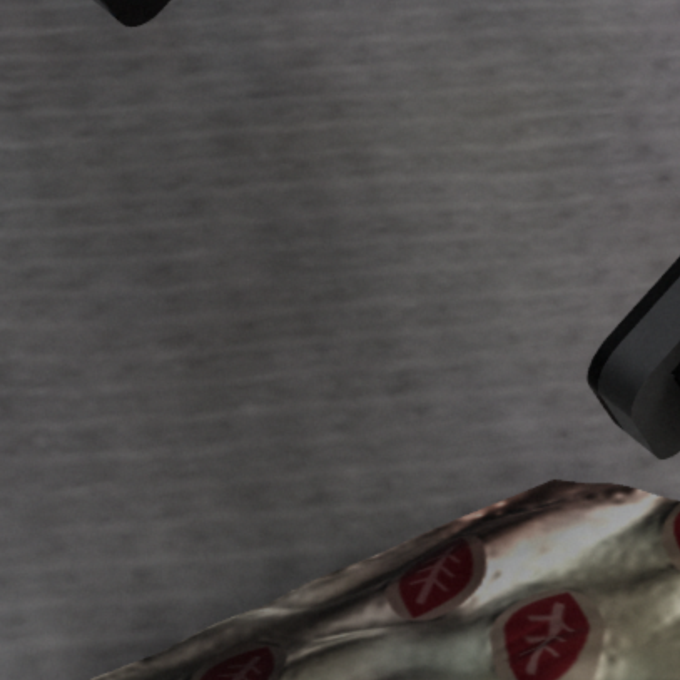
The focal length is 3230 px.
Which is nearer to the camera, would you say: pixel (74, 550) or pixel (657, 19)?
pixel (74, 550)
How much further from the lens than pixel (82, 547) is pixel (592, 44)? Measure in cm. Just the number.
10.6
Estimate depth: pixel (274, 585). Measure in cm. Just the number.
53.1
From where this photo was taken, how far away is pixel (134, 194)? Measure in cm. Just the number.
59.3
